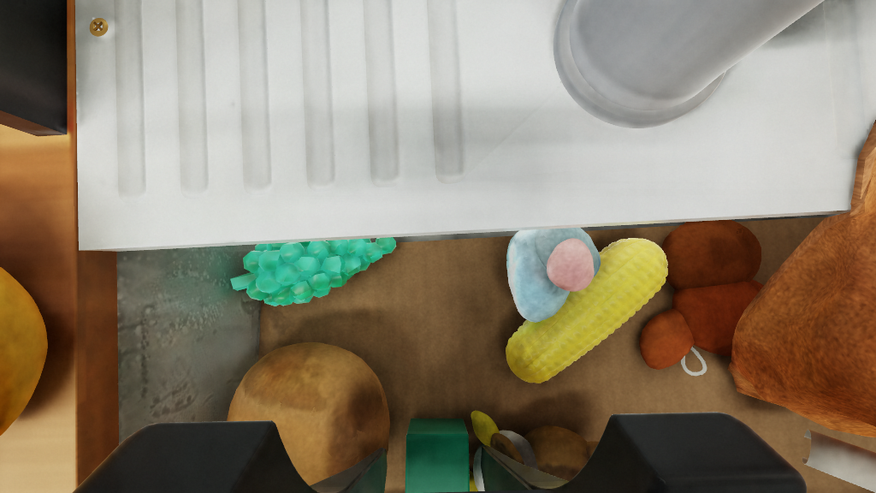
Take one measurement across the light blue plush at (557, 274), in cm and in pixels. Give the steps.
Actual span ≈ 4.0 cm
Edges: (508, 277), (596, 272)
Span in the image = √((596 - 508)² + (277 - 272)²) = 88 px
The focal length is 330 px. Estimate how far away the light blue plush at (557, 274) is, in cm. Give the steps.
Distance from the camera = focal length × actual span / span in the image = 330 × 4.0 / 88 = 15.0 cm
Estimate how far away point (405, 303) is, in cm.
19.1
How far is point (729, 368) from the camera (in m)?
0.161
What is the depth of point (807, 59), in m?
0.090
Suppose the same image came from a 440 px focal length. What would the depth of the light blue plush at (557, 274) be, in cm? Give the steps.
Distance from the camera = focal length × actual span / span in the image = 440 × 4.0 / 88 = 20.0 cm
